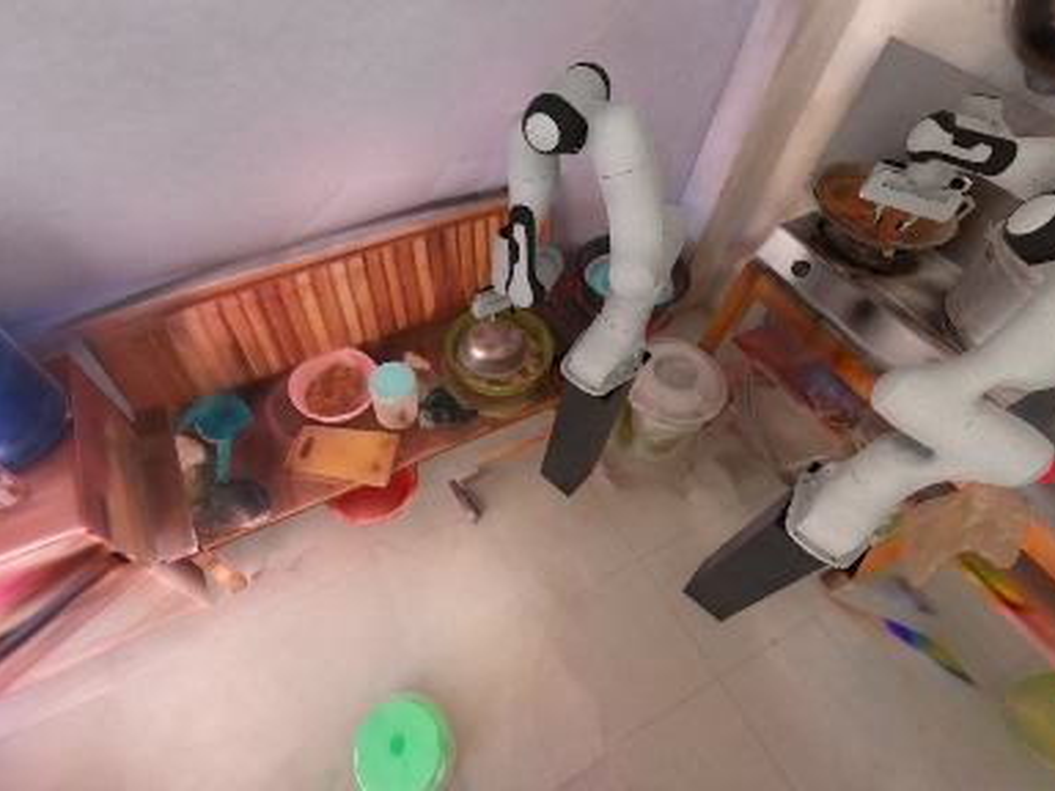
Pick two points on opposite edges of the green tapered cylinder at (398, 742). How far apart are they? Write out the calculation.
True span: about 26.0 cm
Opposite edges: (355, 742), (453, 742)
Span in pixels = 453 - 355 = 98 px
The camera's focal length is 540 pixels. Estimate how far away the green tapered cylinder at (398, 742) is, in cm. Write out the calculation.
Distance = focal length * true span / span in pixels = 540 * 26.0 / 98 = 143.3 cm
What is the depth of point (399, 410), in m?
1.539
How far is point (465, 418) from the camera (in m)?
1.601
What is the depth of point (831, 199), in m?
1.540
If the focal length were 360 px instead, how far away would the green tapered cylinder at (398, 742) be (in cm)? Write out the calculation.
Distance = focal length * true span / span in pixels = 360 * 26.0 / 98 = 95.5 cm
